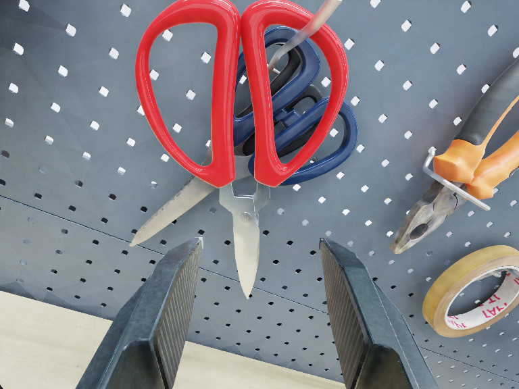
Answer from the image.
1. How long is a straight line from the fingertips to the blue handled shears at pixel x=286, y=94? Reply in plain English.
Approximately 83 millimeters.
2. What's the range from the camera to the red handled scissors at pixel x=238, y=206? Reply in plain English.
Close to 147 millimeters.
3. So if I just push forward from here, do I pass within 30 millimeters of the red handled scissors at pixel x=238, y=206?
Yep
4. Is the tool tip left of the yellow tape at pixel x=509, y=294?
Yep
5. With respect to the TCP, which is closer, pixel x=49, y=324 or pixel x=508, y=70? Reply in plain English.
It's pixel x=508, y=70.
6. Is pixel x=194, y=341 to the gripper's left or to its right? Reply in plain English.
It's left for pixel x=194, y=341.
7. What's the vertical misalignment between the gripper heading and the yellow tape at pixel x=509, y=294, seen in the wrist cam? Reply in plain English.
Roughly 143 millimeters down.
8. Forward distance along the tool axis, fingertips to the yellow tape at pixel x=509, y=294? Reply in plain English.
Looks like 88 millimeters.
